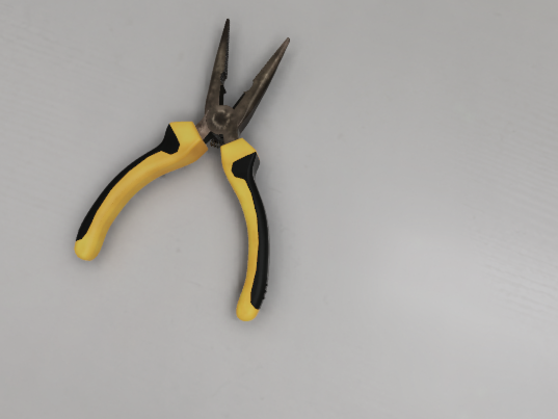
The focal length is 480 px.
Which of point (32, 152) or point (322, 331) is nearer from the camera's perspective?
point (322, 331)

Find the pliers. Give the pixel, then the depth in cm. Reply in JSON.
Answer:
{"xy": [167, 158], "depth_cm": 25.6}

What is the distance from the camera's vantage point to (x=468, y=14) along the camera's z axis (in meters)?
0.280

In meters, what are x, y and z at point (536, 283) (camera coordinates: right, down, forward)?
(0.132, 0.038, 0.244)

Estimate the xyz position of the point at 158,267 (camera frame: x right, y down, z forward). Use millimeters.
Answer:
(-65, 32, 260)

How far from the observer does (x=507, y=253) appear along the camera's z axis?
0.248 meters

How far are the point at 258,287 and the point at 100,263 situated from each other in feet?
0.297

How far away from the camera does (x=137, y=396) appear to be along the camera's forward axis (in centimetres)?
24.6

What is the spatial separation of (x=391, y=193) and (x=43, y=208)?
0.193m

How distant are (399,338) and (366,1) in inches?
7.49

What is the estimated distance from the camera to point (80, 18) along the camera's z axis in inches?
11.72

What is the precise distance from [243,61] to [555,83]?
0.565ft

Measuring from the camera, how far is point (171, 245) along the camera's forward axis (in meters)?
0.262

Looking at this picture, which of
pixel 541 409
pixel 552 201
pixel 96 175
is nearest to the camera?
pixel 541 409

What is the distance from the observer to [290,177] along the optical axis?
26.6 centimetres

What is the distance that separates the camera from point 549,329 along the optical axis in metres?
0.238

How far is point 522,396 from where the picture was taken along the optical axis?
23.2cm
